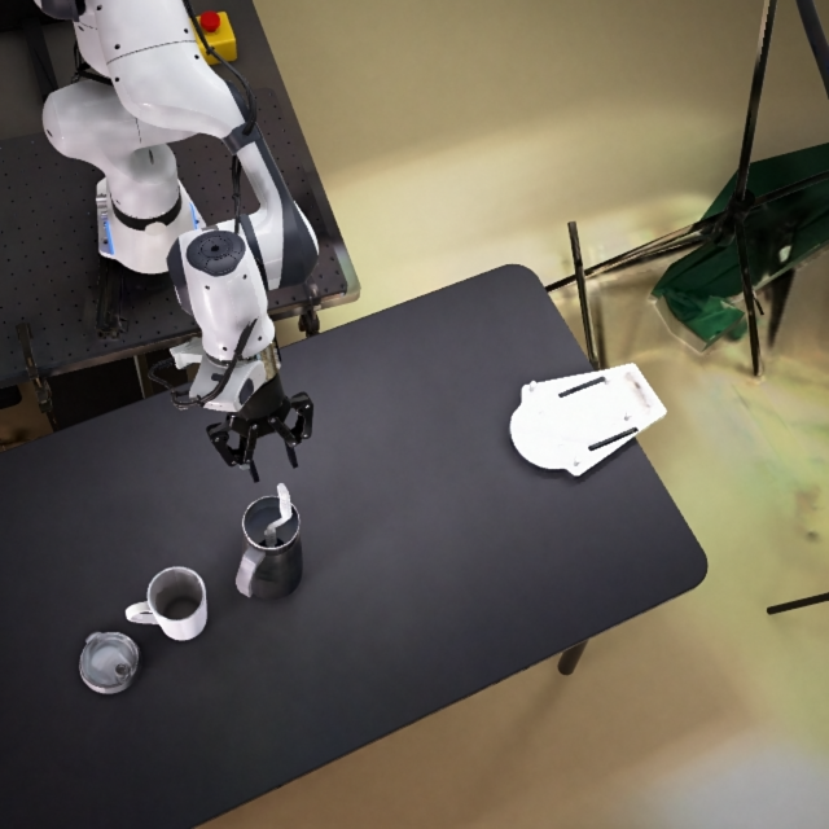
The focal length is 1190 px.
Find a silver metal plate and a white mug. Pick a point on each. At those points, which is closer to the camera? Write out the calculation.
Silver metal plate: pixel (562, 441), depth ~ 205.9 cm
White mug: pixel (175, 588), depth ~ 184.9 cm
Comparison: 184.9 < 205.9
Closer: white mug
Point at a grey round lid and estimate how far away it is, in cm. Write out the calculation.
Position in the image: (113, 653)
Edge pixels: (80, 659), (141, 666)
Apparent size = sqrt((141 - 80)**2 + (666 - 659)**2) = 61 px
Physical size ~ 9.4 cm
Distance from the camera = focal length * physical size / apparent size = 1190 * 9.4 / 61 = 183.4 cm
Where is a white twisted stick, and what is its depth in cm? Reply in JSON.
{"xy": [281, 488], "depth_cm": 162.2}
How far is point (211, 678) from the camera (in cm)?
184.3
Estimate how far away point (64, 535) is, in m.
1.920
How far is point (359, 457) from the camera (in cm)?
202.9
